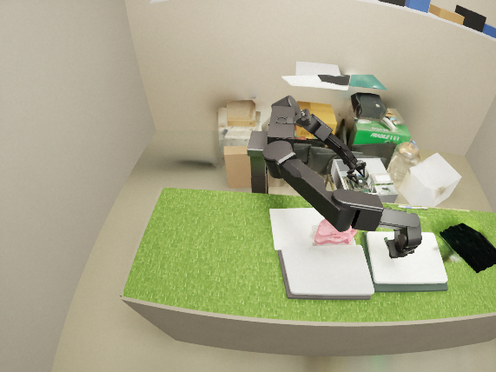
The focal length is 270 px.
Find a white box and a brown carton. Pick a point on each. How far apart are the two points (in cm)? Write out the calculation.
White box: at (422, 184), depth ≈ 209.2 cm
Brown carton: at (238, 111), depth ≈ 240.8 cm
Offset in the image plane ≈ 173.2 cm
Depth offset = 240.8 - 209.2 = 31.6 cm
Straight-line distance = √(offset in the image plane² + depth offset²) = √(173.2² + 31.6²) = 176.1 cm
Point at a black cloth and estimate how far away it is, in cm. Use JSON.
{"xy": [461, 237], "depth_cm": 114.6}
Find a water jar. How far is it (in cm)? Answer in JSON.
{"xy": [404, 153], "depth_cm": 218.7}
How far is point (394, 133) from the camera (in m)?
2.310
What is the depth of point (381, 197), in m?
1.650
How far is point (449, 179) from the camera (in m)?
2.142
